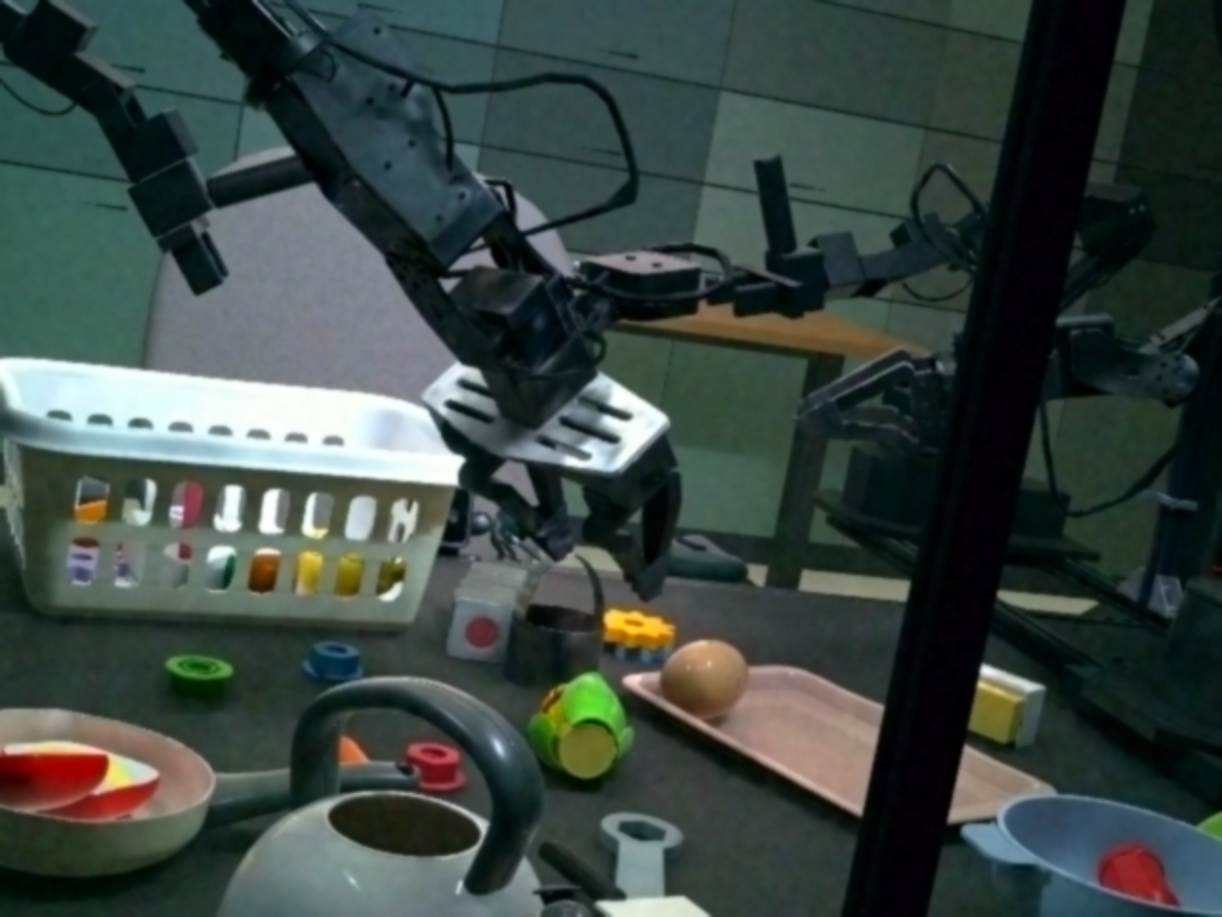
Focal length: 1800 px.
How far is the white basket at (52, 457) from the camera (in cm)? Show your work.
True span ≈ 24.9 cm
Edge pixels: (6, 484), (448, 510)
Span in pixels = √((448 - 6)² + (510 - 484)²) = 443 px
Depth = focal length · true span / span in pixels = 1800 · 24.9 / 443 = 101.2 cm
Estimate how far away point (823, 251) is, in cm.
148.7
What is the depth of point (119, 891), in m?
0.69
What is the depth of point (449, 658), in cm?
104.9
